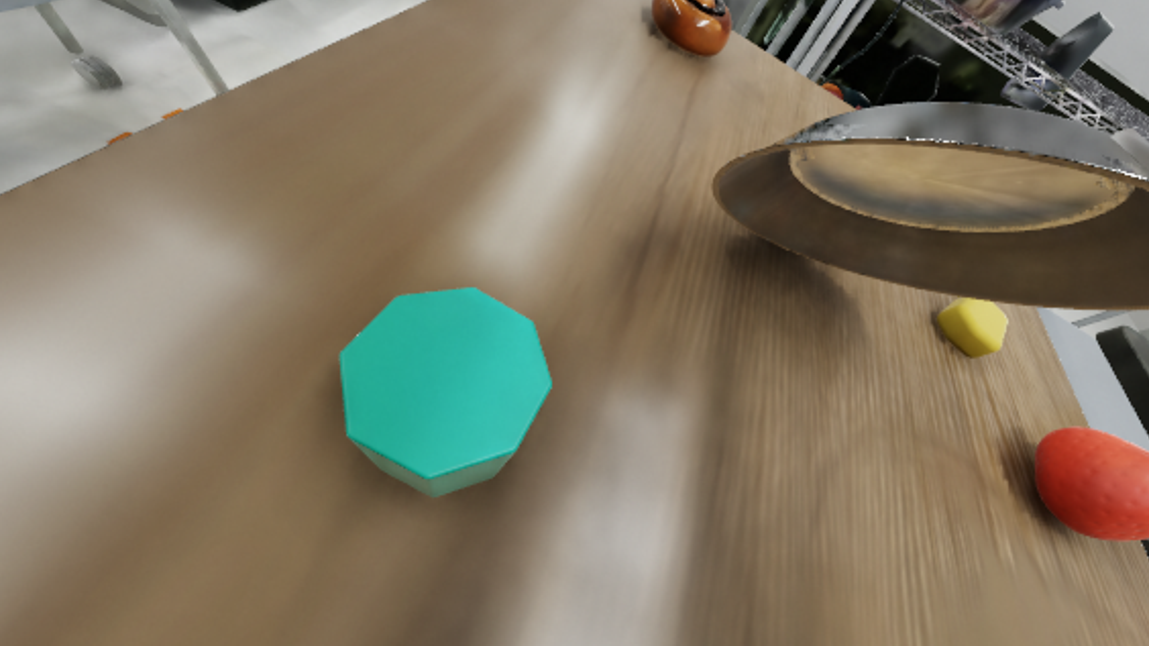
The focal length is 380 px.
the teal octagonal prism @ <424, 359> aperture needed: 3.7cm
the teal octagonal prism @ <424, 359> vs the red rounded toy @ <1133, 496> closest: the teal octagonal prism
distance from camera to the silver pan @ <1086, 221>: 12.0cm
